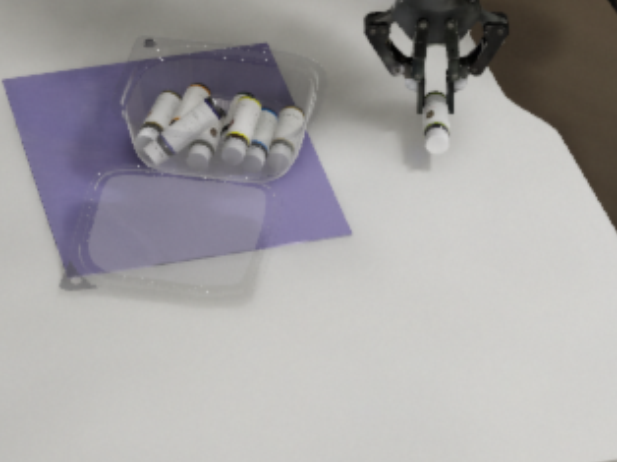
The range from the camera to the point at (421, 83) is 3.36 m.
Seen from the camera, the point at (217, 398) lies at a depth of 3.08 m.
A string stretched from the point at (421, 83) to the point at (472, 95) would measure 0.10 m.
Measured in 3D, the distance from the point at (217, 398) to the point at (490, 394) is 0.23 m.
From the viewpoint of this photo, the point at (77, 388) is 3.09 m away.
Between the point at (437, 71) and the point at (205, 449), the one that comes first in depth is the point at (205, 449).
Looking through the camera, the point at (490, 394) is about 3.08 m away.
